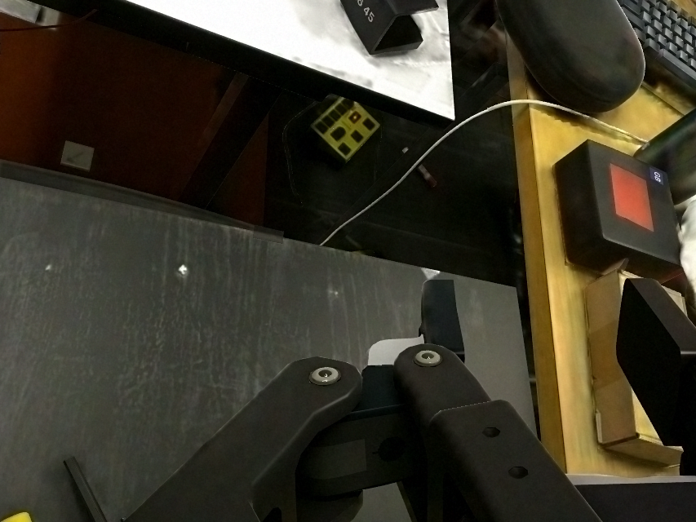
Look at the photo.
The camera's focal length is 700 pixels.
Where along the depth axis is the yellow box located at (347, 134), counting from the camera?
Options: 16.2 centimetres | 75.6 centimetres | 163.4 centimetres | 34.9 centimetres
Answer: 163.4 centimetres
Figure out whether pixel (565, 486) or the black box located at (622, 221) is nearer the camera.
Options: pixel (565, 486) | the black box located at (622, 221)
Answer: pixel (565, 486)
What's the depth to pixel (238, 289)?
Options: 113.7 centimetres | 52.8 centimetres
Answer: 52.8 centimetres
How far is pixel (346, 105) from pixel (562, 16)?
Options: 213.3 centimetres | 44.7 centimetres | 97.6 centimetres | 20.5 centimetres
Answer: 97.6 centimetres
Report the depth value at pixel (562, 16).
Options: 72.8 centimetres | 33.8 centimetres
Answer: 72.8 centimetres
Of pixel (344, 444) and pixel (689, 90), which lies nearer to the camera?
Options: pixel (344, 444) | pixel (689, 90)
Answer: pixel (344, 444)
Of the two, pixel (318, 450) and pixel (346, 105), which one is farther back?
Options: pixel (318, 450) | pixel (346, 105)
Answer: pixel (346, 105)
